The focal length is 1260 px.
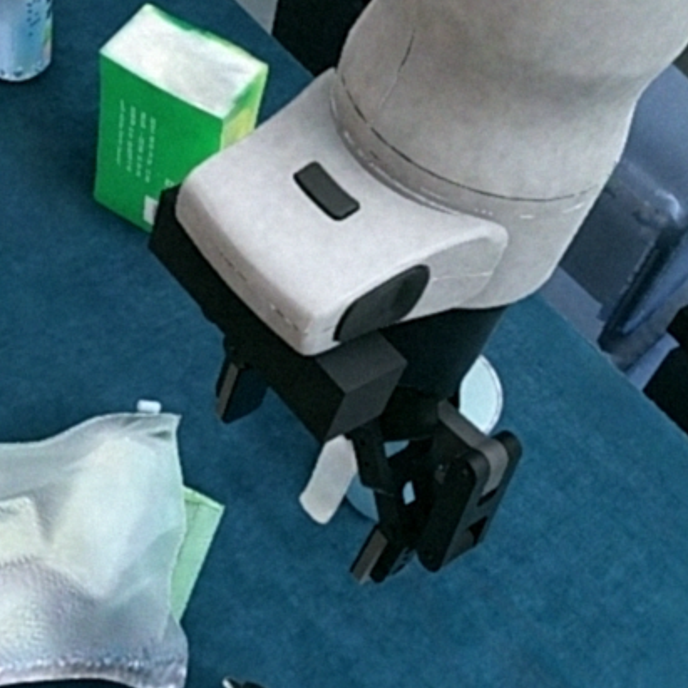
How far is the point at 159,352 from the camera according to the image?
81.7 cm

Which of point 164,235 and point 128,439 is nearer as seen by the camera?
point 164,235

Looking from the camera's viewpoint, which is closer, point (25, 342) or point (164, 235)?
point (164, 235)

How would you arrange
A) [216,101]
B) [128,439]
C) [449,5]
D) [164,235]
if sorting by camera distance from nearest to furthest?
[449,5] → [164,235] → [128,439] → [216,101]

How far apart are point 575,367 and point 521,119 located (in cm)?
55.7

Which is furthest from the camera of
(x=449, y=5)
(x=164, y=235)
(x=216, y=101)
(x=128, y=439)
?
(x=216, y=101)

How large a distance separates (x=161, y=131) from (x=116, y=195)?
83 mm

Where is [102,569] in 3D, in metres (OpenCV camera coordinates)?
(-0.128, 0.120, 0.655)

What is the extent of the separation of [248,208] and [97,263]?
1.688 feet

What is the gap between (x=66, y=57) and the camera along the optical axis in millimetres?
968

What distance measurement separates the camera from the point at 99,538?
66.2cm

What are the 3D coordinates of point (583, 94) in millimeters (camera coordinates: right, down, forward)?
(62, -64, 335)

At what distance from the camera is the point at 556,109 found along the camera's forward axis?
1.112ft

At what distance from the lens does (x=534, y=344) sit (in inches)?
34.91

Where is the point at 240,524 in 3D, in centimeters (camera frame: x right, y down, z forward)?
(-6.2, 10.9, 75.2)

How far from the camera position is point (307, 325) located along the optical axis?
34.4 cm

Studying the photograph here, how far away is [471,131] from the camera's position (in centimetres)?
34.5

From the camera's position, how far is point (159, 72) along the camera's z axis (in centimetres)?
78.9

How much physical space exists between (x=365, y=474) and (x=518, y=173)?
0.504 ft

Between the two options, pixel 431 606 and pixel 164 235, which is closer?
pixel 164 235

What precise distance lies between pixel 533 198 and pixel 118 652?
0.382m

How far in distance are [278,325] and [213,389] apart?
46.2 centimetres

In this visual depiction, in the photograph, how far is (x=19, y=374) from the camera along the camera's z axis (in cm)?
78.4
